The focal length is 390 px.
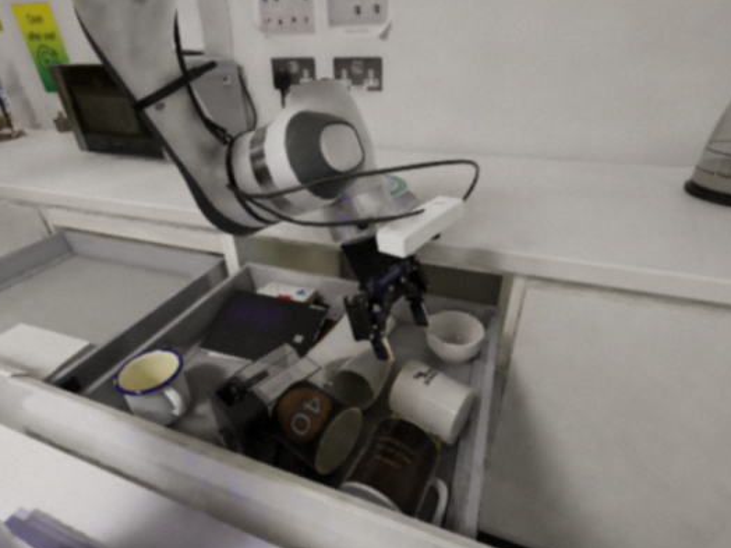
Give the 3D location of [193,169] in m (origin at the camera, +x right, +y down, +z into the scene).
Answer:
(-0.178, -0.107, 0.397)

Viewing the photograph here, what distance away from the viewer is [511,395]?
2.451 ft

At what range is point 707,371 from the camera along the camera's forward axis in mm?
595

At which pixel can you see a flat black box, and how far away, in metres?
[268, 328], 0.728 metres

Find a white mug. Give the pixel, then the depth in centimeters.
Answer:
(434,402), 51.8 centimeters

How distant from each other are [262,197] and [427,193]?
21.82 inches

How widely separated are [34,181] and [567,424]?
53.73 inches

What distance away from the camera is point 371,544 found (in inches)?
13.81

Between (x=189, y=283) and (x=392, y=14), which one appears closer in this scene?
(x=189, y=283)

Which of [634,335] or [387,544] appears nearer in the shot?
[387,544]

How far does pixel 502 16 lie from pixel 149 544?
3.851 feet

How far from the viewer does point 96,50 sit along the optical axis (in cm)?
33.0

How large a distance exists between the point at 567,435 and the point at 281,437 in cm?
55.9

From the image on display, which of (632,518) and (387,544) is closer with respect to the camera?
(387,544)

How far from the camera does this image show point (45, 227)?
1030mm

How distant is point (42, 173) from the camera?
1.05 m

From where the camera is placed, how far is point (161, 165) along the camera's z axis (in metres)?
1.10

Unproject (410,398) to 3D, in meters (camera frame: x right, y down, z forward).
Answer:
(0.061, 0.171, 0.534)

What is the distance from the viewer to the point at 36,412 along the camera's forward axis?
48.8cm
